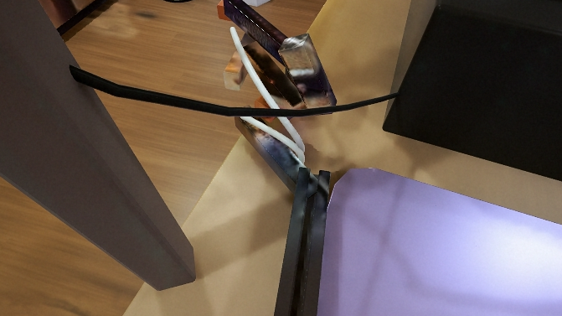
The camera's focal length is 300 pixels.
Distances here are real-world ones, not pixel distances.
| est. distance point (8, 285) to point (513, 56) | 126 centimeters |
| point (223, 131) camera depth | 127 centimeters |
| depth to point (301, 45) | 22 centimeters |
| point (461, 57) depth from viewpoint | 22 centimeters |
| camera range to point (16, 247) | 97 centimeters |
